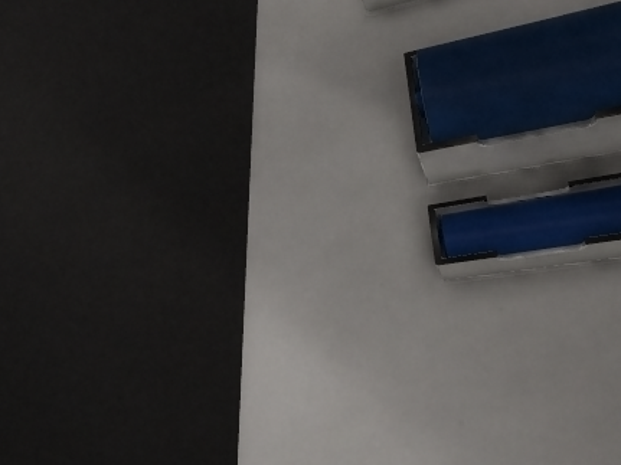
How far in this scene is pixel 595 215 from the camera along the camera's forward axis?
153 mm

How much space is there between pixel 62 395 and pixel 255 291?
0.08m

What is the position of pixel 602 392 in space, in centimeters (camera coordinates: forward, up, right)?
(15.1, -3.8, 7.1)

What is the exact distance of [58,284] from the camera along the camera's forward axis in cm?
23.2

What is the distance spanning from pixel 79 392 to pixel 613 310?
0.17 metres

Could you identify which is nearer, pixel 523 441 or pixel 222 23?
pixel 523 441

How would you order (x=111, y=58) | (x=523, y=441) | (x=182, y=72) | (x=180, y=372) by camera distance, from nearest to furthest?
(x=523, y=441), (x=180, y=372), (x=182, y=72), (x=111, y=58)

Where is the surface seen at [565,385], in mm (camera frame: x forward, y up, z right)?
(154, -37, 63)

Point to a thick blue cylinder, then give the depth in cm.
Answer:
[528, 91], 15.9 cm

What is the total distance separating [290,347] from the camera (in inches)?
7.17

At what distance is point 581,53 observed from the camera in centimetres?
15.4

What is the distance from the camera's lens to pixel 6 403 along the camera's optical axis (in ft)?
0.71

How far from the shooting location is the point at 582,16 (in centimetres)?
15.8

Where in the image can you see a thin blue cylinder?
(467, 236)

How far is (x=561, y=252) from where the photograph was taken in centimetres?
15.8

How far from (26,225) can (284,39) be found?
0.436ft

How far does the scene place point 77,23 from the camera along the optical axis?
0.30 metres

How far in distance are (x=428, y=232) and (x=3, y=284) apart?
17.0cm
